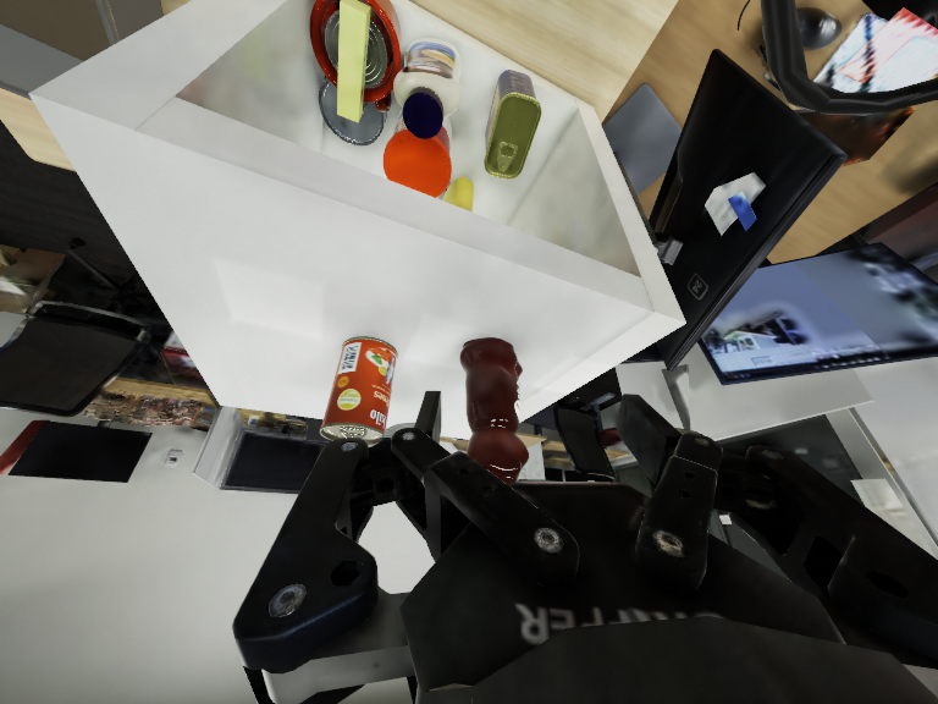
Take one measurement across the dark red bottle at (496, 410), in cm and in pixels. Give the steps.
Physical span ≈ 4.5 cm
Endpoints: (466, 413), (520, 409)
Apparent span = sqrt((520 - 466)^2 + (413 - 409)^2) = 54 px
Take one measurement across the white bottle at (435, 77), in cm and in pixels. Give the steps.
Physical span ≈ 6.1 cm
Endpoints: (403, 69), (459, 83)
Apparent span = sqrt((459 - 403)^2 + (83 - 69)^2) = 58 px
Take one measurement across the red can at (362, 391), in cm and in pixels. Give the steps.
Physical span ≈ 5.1 cm
Endpoints: (333, 383), (390, 399)
Apparent span = sqrt((390 - 333)^2 + (399 - 383)^2) = 59 px
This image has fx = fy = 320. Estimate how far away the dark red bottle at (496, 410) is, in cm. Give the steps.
Depth = focal length * physical span / apparent span = 320 * 4.5 / 54 = 26.7 cm
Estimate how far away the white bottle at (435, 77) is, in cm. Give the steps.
Depth = focal length * physical span / apparent span = 320 * 6.1 / 58 = 33.7 cm
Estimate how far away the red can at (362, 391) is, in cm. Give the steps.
Depth = focal length * physical span / apparent span = 320 * 5.1 / 59 = 27.7 cm
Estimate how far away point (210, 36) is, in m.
0.210
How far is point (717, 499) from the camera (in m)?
0.107
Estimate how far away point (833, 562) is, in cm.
8.6
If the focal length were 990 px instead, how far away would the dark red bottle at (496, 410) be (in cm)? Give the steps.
Depth = focal length * physical span / apparent span = 990 * 4.5 / 54 = 82.5 cm
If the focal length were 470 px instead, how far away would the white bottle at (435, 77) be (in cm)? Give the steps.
Depth = focal length * physical span / apparent span = 470 * 6.1 / 58 = 49.4 cm
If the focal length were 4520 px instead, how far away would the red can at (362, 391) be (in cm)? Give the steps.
Depth = focal length * physical span / apparent span = 4520 * 5.1 / 59 = 390.7 cm
